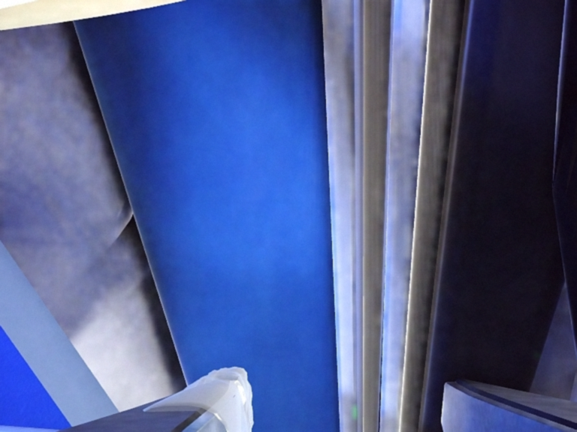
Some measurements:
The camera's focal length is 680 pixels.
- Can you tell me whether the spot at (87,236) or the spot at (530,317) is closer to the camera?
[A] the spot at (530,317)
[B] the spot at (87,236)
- A
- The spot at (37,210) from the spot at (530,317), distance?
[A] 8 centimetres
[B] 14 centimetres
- A
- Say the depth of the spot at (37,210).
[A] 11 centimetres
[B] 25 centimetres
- A
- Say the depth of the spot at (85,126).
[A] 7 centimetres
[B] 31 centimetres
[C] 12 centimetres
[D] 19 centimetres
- C
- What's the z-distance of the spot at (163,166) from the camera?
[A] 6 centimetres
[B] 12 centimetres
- B
